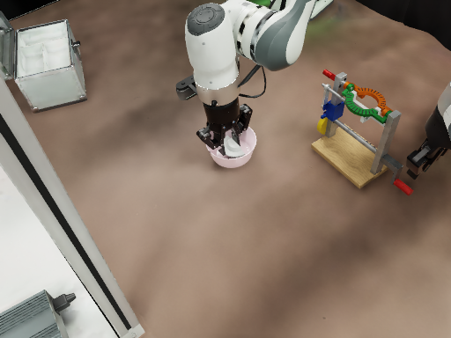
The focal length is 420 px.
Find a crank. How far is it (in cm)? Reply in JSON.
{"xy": [395, 165], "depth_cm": 87.5}
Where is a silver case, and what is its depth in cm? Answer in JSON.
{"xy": [57, 86], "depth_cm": 112.7}
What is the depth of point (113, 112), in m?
1.150
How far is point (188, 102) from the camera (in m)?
1.156
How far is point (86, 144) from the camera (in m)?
1.077
